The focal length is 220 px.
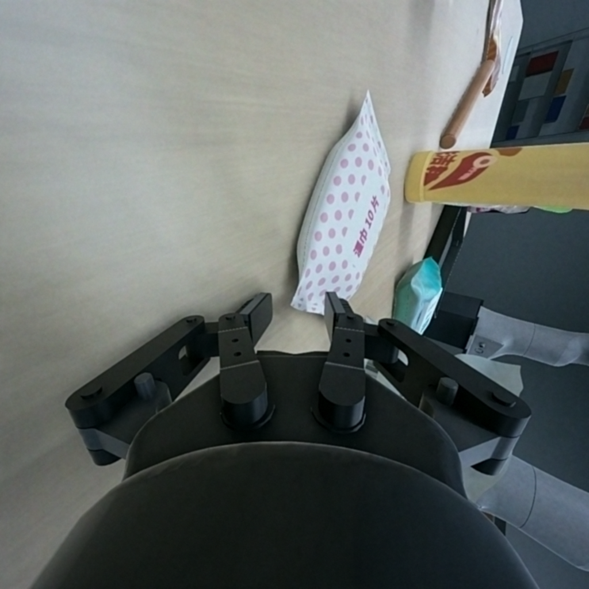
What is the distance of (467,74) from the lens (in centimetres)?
38.8

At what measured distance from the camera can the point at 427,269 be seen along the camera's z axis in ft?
1.319

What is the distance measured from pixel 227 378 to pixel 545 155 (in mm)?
361

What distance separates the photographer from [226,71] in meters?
0.102

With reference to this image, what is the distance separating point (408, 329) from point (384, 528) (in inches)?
3.64

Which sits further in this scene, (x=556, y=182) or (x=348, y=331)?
(x=556, y=182)

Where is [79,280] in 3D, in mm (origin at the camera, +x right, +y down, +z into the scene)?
(-81, -5, 83)

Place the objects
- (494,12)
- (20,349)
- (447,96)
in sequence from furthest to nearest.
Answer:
(494,12), (447,96), (20,349)

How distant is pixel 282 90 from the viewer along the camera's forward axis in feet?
0.412

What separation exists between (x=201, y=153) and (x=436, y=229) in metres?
0.564

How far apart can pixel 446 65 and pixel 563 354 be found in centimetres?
80.9

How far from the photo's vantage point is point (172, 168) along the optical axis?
0.314ft

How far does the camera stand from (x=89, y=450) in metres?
0.068

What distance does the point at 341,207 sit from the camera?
0.531 ft

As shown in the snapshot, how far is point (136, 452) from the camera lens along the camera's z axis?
52 millimetres

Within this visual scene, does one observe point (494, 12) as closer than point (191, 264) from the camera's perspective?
No

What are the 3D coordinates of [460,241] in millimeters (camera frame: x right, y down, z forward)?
(542, -172, 718)
